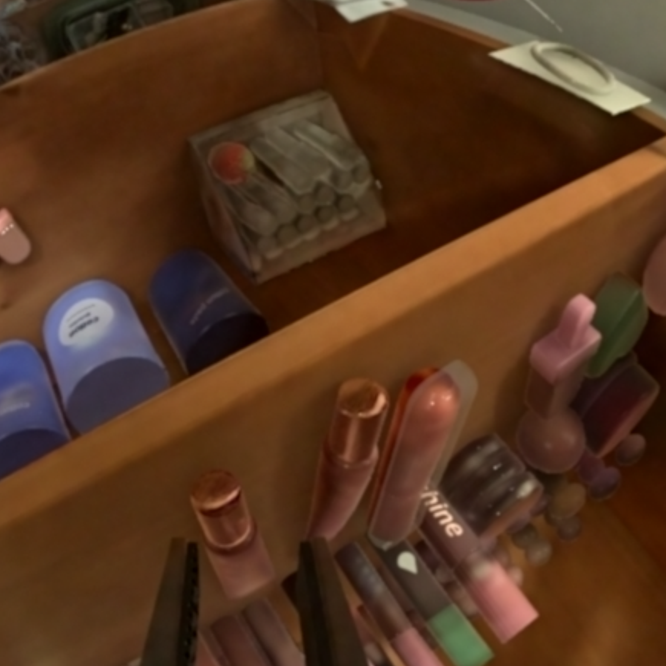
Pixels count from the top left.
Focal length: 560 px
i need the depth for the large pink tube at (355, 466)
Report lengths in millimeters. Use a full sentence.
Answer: The z-distance from the camera to the large pink tube at (355, 466) is 179 millimeters.
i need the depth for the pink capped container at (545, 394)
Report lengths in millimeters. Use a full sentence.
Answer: The z-distance from the camera to the pink capped container at (545, 394) is 262 millimeters.
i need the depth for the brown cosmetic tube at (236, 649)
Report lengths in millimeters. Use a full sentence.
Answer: The z-distance from the camera to the brown cosmetic tube at (236, 649) is 240 millimeters.
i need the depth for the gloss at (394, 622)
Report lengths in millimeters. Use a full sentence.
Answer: The z-distance from the camera to the gloss at (394, 622) is 251 millimeters.
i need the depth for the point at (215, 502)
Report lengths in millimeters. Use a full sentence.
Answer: The z-distance from the camera to the point at (215, 502) is 153 millimeters.
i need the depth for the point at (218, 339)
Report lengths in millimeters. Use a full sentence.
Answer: The z-distance from the camera to the point at (218, 339) is 489 millimeters.
